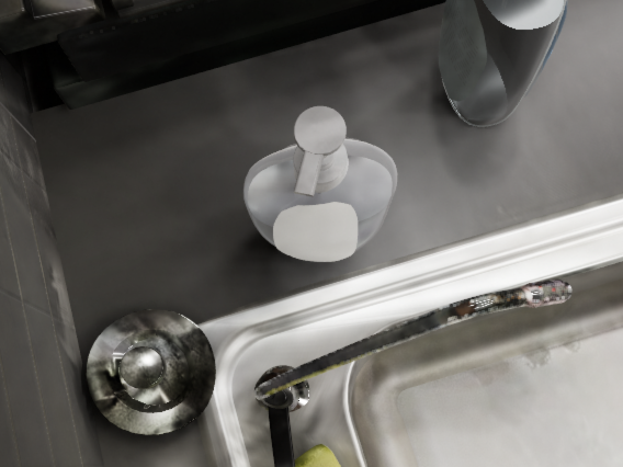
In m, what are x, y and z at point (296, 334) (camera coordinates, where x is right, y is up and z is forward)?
(-0.010, -0.068, 0.523)

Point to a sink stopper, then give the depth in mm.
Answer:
[128,376], 481 mm

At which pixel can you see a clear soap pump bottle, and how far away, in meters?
(280, 218), 0.454 meters

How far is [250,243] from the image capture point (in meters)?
0.544

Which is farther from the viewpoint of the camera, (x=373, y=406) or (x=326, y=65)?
(x=373, y=406)

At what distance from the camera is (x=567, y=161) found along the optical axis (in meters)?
0.554

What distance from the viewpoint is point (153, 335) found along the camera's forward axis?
51.9 cm

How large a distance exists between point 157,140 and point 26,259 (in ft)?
0.463

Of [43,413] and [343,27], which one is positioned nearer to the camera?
[43,413]

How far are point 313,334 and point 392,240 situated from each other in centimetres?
8.6

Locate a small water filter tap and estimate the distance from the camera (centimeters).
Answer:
(268, 387), 40.1 centimeters

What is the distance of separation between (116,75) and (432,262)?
0.847 ft

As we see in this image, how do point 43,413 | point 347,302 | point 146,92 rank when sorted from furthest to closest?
point 146,92 > point 347,302 > point 43,413

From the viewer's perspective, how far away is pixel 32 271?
0.475 meters

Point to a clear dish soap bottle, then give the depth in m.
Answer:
[479, 79], 0.500 m

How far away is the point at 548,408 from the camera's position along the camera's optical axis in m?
0.633

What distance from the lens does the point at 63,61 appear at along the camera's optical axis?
0.551 m

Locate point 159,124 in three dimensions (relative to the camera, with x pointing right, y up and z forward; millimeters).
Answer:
(-112, 80, 572)

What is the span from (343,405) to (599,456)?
24.6 centimetres

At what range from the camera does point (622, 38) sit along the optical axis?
1.903 ft

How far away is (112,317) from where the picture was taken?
532 mm
